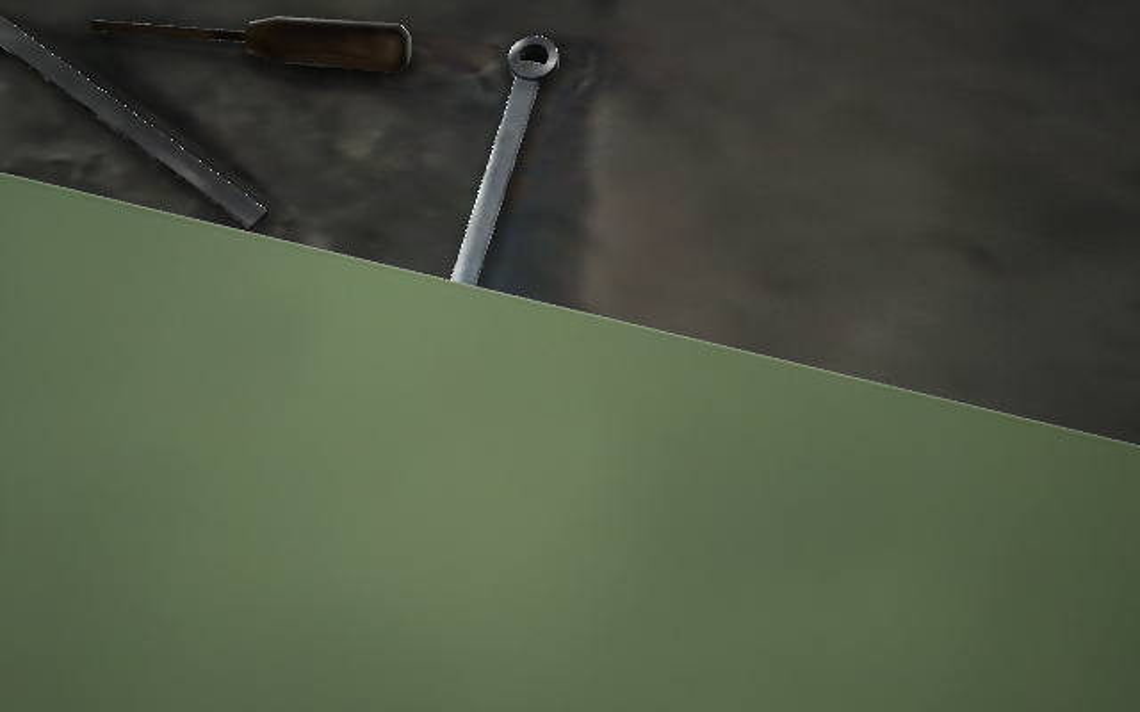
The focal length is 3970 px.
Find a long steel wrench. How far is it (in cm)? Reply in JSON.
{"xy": [503, 146], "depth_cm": 202.3}
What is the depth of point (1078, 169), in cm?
198.0
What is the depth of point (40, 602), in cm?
94.7
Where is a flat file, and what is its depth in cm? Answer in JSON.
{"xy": [232, 198], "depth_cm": 202.4}
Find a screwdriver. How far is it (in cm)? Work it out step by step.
Location: (387, 43)
Opposite edges: (90, 28), (411, 49)
Span in pixels = √((411 - 90)² + (49 - 28)²) = 322 px
Physical span ≈ 17.5 cm
Distance from the camera = focal length · physical span / span in pixels = 3970 · 17.5 / 322 = 215.8 cm
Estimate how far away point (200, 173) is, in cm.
203.4
